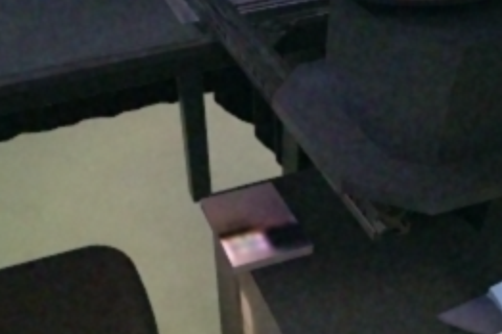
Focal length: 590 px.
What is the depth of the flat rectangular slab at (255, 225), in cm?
62.6
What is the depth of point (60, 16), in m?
0.566
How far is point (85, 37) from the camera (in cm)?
52.3
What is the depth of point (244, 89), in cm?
126.6
